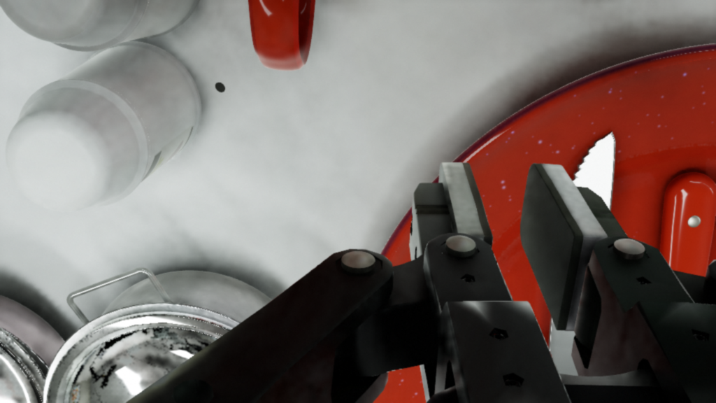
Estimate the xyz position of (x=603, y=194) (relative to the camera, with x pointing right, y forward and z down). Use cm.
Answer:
(8.3, 23.9, -0.2)

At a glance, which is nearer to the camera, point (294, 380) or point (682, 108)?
point (294, 380)

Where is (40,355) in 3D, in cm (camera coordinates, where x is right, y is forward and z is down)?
(-12.1, 27.0, 5.9)

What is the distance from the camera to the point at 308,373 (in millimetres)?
103

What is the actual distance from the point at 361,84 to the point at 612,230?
0.126 m

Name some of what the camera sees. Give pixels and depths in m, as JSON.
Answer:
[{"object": "small steel pot", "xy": [213, 287], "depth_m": 0.261}, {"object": "white shaker", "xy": [122, 114], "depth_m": 0.200}]

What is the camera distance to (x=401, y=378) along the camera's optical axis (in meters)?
0.271

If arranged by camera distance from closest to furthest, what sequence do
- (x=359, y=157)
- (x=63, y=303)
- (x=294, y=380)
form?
1. (x=294, y=380)
2. (x=359, y=157)
3. (x=63, y=303)

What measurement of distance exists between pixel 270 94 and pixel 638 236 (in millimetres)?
145

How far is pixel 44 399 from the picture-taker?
10.00 inches

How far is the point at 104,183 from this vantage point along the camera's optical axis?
0.628 ft

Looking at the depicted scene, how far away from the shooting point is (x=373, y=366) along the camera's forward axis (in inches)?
4.75

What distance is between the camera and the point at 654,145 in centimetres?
23.7

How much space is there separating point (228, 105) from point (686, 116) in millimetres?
155

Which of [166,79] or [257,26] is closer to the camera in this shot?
[257,26]

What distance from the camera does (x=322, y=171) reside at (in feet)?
0.856

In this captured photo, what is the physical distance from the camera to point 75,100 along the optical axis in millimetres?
192

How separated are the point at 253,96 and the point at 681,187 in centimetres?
15.4
